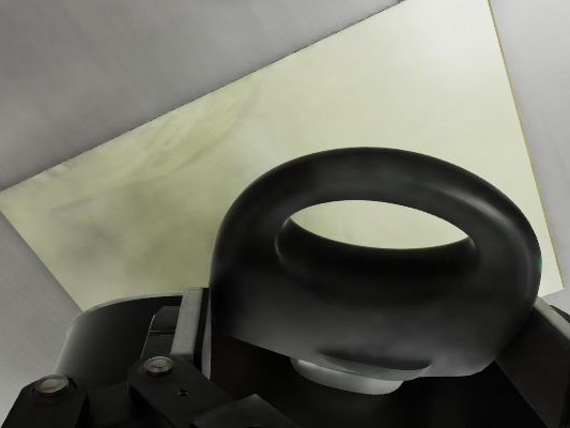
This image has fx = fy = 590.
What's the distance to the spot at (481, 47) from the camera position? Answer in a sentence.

The depth is 11.6 inches.

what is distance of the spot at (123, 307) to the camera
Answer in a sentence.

I'd estimate 8.2 inches.

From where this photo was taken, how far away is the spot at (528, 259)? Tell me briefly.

Maybe 5.2 inches.

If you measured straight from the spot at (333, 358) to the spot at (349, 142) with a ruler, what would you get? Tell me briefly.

Looks like 7.4 inches.

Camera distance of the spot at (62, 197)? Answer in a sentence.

I'd estimate 12.7 inches.

